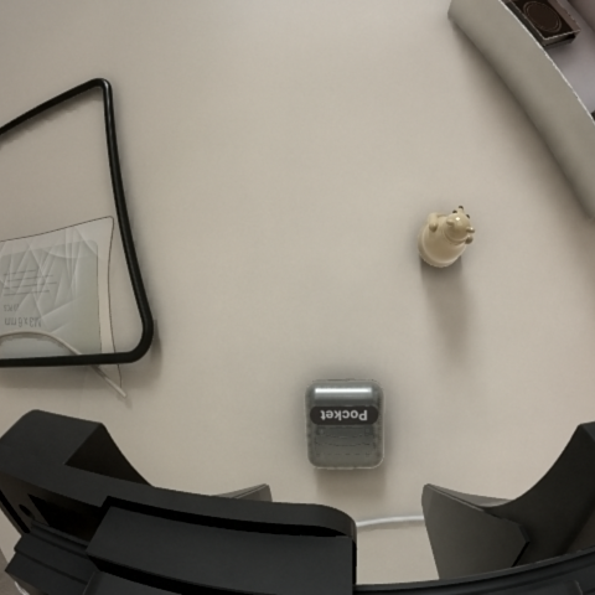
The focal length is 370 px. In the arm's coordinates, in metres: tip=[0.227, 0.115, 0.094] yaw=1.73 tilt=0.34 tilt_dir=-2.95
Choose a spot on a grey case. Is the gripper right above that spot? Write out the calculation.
Grey case: pixel (345, 404)
Where the gripper would land: (347, 464)
Gap right in the image ≈ -0.001 m
Gap up in the image ≈ 0.032 m
Image right, in the arm's axes = (cos(yaw), sin(yaw)) = (cos(1.73), sin(1.73)) = (-0.159, 0.987)
Image up, in the arm's axes = (-sin(yaw), cos(yaw)) = (-0.987, -0.159)
Move = gap right × image right + gap up × image up = -0.001 × (-0.159, 0.987) + 0.032 × (-0.987, -0.159) = (-0.031, -0.006) m
Goal = tip + move = (0.227, 0.115) + (-0.031, -0.006) = (0.196, 0.109) m
Length of the move = √((-0.031)² + (-0.006)²) = 0.032 m
Lined up (within 0.02 m)? 0.032 ≥ 0.02, so no
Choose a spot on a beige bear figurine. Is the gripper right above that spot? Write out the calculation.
Beige bear figurine: pixel (453, 239)
Where the gripper would land: (347, 464)
Gap right in the image ≈ 0.047 m
Gap up in the image ≈ 0.109 m
Image right, in the arm's axes = (cos(yaw), sin(yaw)) = (cos(1.73), sin(1.73)) = (-0.159, 0.987)
Image up, in the arm's axes = (-sin(yaw), cos(yaw)) = (-0.987, -0.159)
Move = gap right × image right + gap up × image up = 0.047 × (-0.159, 0.987) + 0.109 × (-0.987, -0.159) = (-0.115, 0.029) m
Goal = tip + move = (0.227, 0.115) + (-0.115, 0.029) = (0.112, 0.144) m
Length of the move = √((-0.115)² + 0.029²) = 0.119 m
Lined up (within 0.02 m)? 0.119 ≥ 0.02, so no
